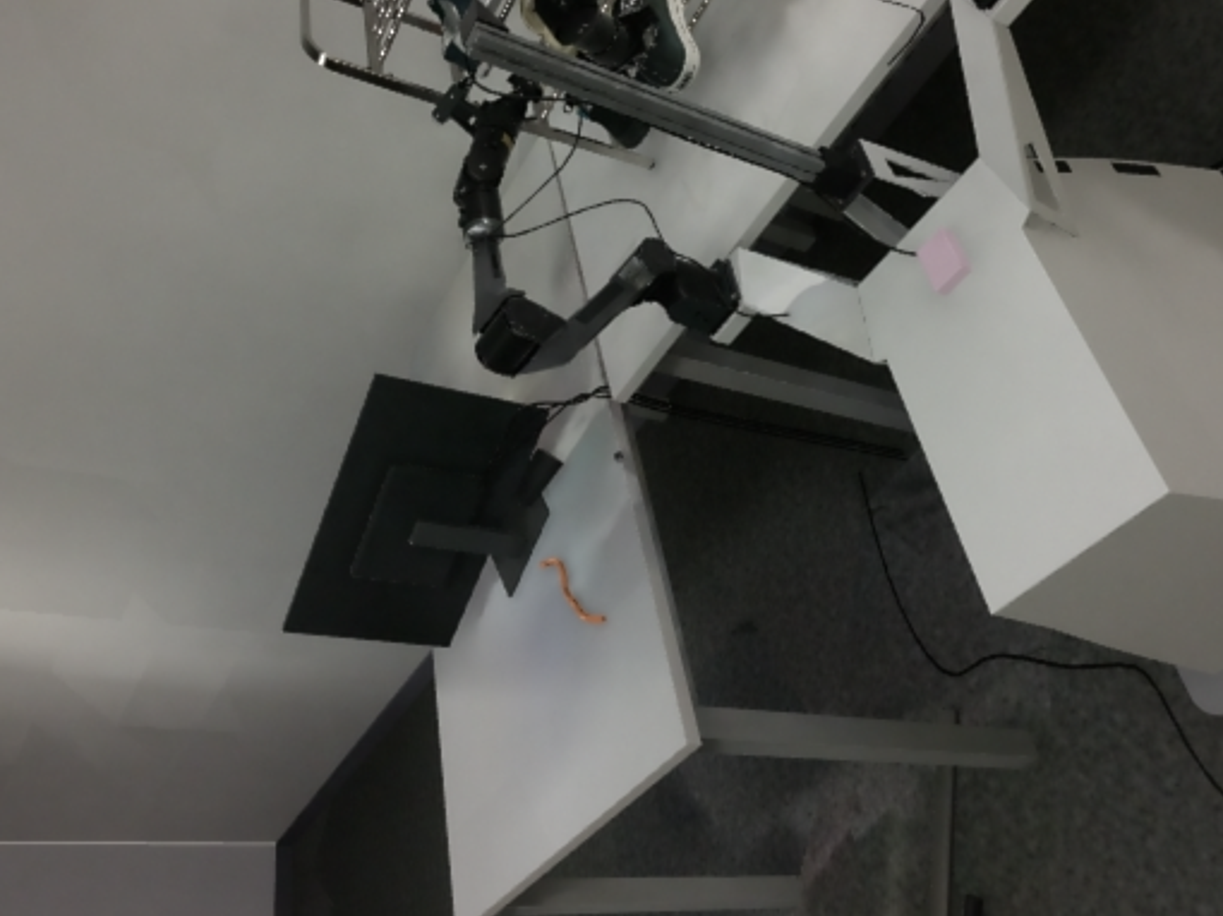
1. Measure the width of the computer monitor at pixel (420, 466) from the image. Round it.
Just about 39 centimeters.
